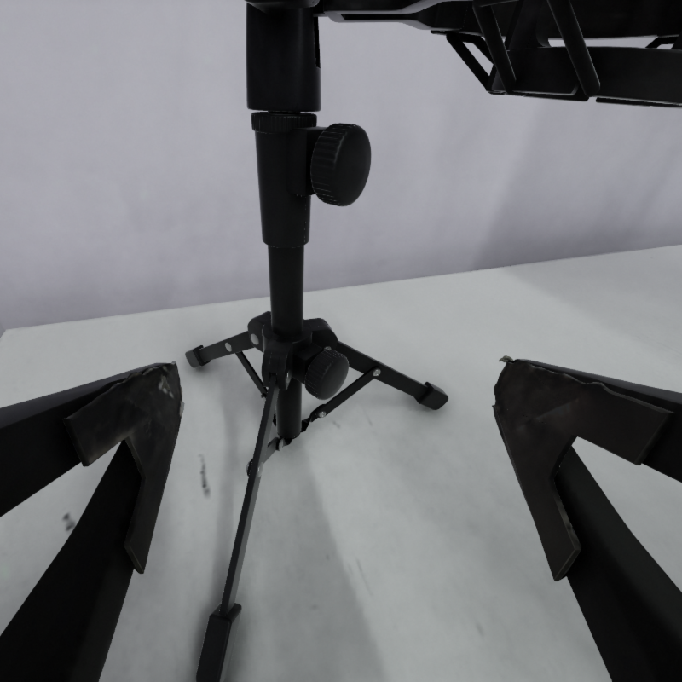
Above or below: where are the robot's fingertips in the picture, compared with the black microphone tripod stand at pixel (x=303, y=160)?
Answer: below
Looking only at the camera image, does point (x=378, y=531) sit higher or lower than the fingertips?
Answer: lower
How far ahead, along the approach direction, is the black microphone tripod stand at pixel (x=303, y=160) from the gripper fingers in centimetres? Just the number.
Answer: 4.7
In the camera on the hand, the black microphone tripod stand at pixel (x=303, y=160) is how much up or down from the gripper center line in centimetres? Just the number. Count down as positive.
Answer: -4.8
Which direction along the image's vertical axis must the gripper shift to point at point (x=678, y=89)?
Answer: up
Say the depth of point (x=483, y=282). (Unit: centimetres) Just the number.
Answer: 37.9
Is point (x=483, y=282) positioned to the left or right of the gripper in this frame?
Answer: right
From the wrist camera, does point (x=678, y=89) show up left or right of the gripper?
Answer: right
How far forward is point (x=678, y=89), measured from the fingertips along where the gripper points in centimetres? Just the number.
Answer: 1.5
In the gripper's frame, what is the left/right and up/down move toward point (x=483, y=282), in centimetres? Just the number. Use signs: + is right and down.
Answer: 19.2, 7.4
